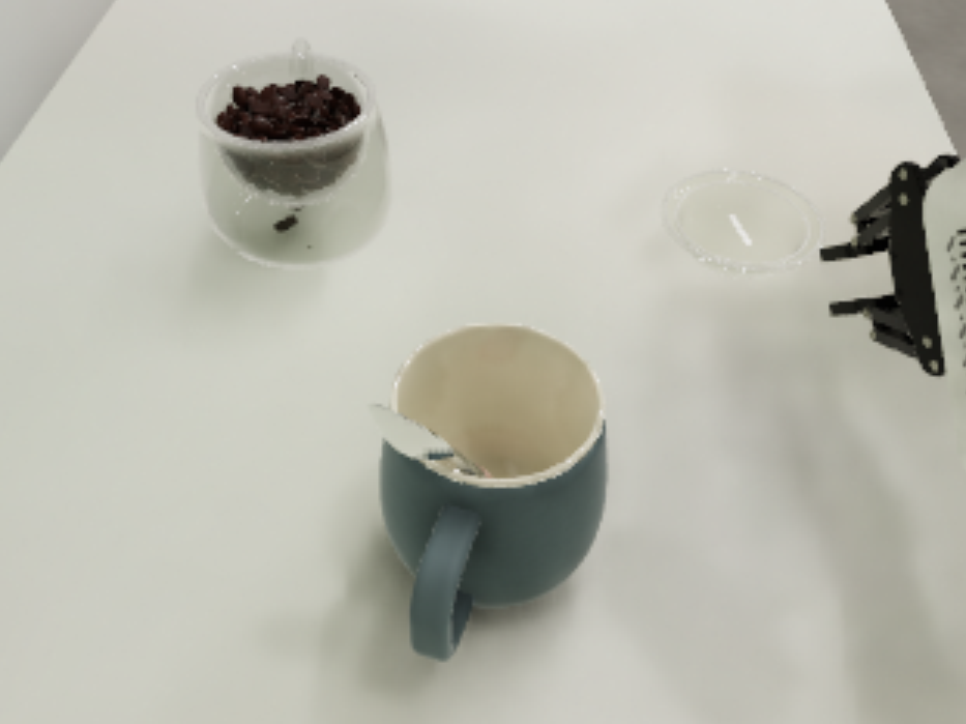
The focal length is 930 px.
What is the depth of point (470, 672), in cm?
36.0
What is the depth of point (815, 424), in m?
0.450
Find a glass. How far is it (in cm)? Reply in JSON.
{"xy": [265, 184], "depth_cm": 46.0}
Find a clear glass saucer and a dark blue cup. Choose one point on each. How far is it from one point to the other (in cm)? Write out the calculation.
Clear glass saucer: at (743, 225), depth: about 54.6 cm
Dark blue cup: at (535, 523), depth: about 32.5 cm
Offset across the image: about 19.5 cm
Depth offset = 54.6 - 32.5 = 22.1 cm
Distance = sqrt(offset across the image^2 + depth offset^2) = sqrt(19.5^2 + 22.1^2) = 29.5 cm
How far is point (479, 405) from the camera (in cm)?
40.3
